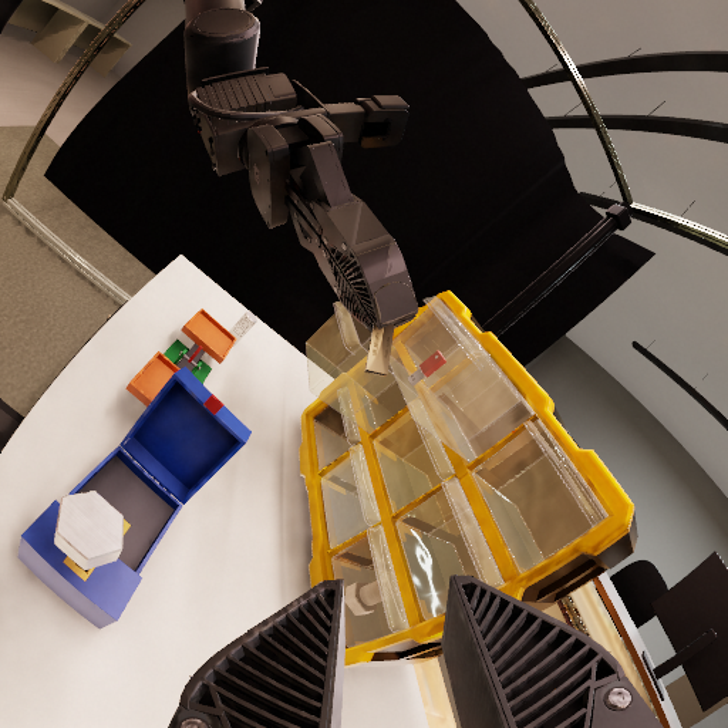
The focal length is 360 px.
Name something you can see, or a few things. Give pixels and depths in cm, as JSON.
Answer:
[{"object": "balance scale", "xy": [212, 336], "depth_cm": 46.3}, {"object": "blue box", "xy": [174, 454], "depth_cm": 27.1}]

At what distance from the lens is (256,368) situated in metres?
0.582

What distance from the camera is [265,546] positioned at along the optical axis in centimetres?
33.8

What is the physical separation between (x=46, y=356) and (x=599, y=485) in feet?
4.237

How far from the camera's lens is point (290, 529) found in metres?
0.388

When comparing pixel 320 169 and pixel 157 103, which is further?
pixel 157 103

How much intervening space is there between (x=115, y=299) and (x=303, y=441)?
1193mm

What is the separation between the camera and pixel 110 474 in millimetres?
230

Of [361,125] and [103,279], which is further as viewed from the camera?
[103,279]

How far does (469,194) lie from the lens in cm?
160.0

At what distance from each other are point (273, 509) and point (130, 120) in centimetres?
179.1

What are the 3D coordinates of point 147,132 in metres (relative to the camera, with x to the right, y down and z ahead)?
(-1.002, -1.068, 1.185)

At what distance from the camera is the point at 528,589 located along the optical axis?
0.730 feet

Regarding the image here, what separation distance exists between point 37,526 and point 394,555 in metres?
0.299

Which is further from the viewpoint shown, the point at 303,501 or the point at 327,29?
the point at 327,29

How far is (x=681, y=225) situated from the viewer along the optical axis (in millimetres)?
1064

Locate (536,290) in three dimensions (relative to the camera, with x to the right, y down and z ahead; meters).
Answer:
(0.812, -0.344, 1.514)

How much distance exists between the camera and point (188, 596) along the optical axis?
0.748 ft
